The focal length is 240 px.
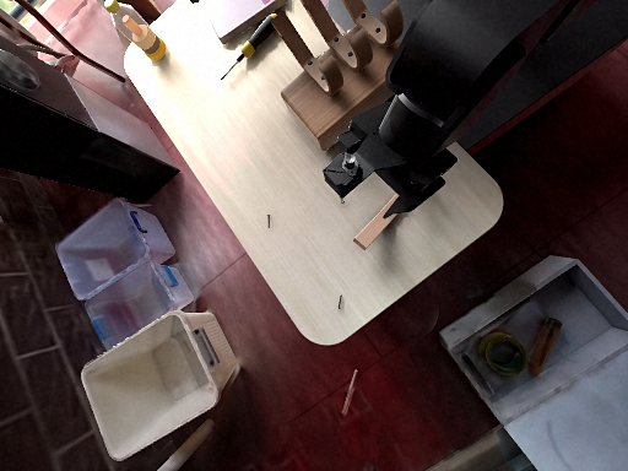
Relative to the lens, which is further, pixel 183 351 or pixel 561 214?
pixel 183 351

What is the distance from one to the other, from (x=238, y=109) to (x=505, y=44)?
0.47m

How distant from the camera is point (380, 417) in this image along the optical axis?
0.83m

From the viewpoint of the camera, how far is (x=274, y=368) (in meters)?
0.91

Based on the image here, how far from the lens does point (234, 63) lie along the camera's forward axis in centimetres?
49.6

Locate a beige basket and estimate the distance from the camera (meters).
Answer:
(185, 372), 0.978 meters

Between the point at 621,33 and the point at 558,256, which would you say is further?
the point at 558,256

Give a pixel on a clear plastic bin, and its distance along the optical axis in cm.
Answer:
(125, 248), 108.7 cm

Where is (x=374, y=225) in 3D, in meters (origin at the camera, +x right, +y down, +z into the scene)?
(0.099, -0.017, 0.401)

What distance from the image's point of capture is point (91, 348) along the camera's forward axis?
37.15 inches

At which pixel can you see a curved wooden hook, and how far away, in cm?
(329, 81), 35.8 cm

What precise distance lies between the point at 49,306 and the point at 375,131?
1310 mm

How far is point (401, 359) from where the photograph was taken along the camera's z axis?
829mm

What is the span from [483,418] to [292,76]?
1095 millimetres

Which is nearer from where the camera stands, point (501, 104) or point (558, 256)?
point (501, 104)

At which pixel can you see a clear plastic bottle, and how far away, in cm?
(128, 28), 47.7 cm

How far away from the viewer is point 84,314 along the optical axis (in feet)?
3.28

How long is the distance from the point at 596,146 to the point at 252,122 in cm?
105.2

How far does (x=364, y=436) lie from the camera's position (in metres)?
0.83

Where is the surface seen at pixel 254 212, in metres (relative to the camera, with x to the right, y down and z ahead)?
(-0.115, -0.044, 0.474)

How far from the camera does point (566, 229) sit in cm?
76.7
